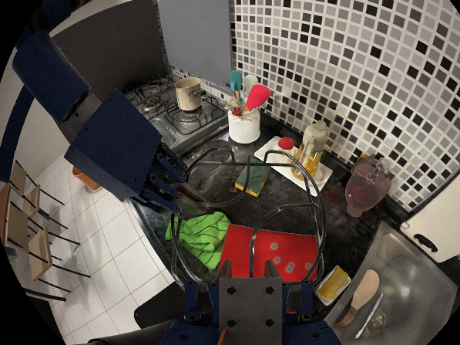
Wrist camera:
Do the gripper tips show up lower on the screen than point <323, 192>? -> Yes.
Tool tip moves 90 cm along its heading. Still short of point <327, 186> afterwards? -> No.
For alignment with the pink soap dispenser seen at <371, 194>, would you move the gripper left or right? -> Right, judging by the image.
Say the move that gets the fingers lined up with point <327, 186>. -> 26.0 cm right and 8.1 cm up in the gripper frame.
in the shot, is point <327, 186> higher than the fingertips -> Yes.
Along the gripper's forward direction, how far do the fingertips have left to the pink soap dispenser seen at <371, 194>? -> Roughly 20.6 cm ahead of the tips.
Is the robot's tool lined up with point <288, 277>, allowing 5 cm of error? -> No.
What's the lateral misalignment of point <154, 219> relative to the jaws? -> I'd say 27.5 cm left.
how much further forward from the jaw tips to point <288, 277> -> 14.9 cm forward.
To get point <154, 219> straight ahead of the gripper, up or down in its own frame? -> In the gripper's frame, the vertical direction toward point <154, 219> is down.
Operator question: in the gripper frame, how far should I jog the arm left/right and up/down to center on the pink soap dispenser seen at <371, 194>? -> The in-plane displacement from the gripper axis to the pink soap dispenser seen at <371, 194> amounts to 32.6 cm right and 5.7 cm up.
